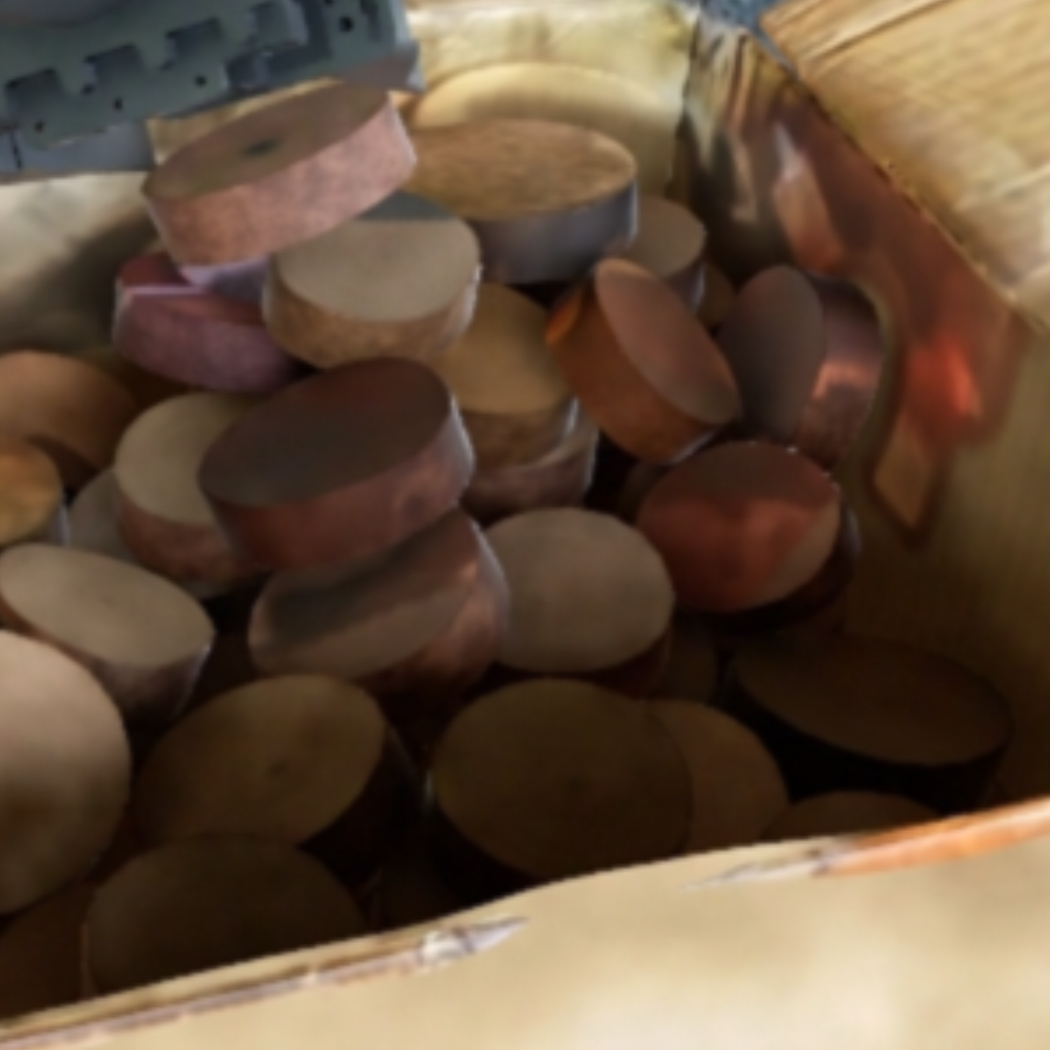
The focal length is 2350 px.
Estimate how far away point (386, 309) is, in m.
0.589
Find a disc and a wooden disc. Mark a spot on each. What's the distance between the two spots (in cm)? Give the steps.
Disc: pixel (355, 474), depth ~ 54.4 cm
Wooden disc: pixel (365, 145), depth ~ 58.4 cm
Difference across the image ~ 8.3 cm
Depth difference = 58.4 - 54.4 = 4.0 cm
Total distance = sqrt(difference across the image**2 + depth difference**2) = sqrt(8.3**2 + 4.0**2) = 9.2 cm
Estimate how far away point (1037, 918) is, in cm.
40.5
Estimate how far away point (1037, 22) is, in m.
0.612
